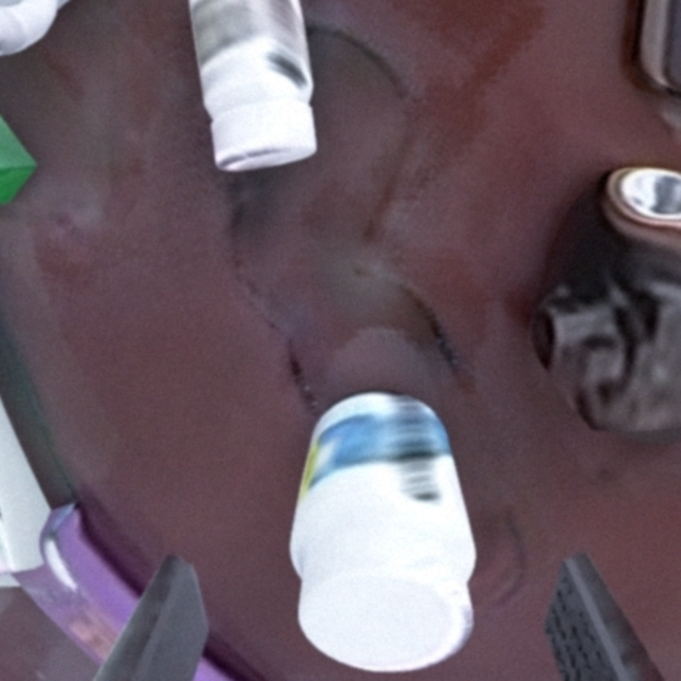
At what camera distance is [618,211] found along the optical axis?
0.430ft

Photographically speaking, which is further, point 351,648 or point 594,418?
point 594,418

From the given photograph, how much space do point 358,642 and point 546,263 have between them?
4.73 inches

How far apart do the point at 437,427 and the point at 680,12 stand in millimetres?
157

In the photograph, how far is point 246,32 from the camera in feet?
0.36

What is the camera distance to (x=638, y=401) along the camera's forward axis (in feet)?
0.43

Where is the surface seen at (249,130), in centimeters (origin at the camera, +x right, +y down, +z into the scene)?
(-2.3, -5.0, 11.8)

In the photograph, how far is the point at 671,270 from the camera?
4.69 inches

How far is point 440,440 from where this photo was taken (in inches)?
6.10

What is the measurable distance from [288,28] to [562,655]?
0.16 m

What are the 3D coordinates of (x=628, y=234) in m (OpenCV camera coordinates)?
(0.079, -0.027, 0.127)

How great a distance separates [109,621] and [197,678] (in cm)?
4.8

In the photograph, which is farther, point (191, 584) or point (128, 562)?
point (128, 562)

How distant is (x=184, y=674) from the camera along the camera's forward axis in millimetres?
96

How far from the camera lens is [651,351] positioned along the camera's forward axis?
0.411ft

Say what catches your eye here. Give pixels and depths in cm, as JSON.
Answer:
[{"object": "small white pill bottle", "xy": [234, 69], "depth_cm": 11.3}, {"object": "large white pill bottle", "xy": [408, 464], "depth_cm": 13.0}]

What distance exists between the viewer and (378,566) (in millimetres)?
99

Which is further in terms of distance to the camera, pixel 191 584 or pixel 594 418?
pixel 594 418
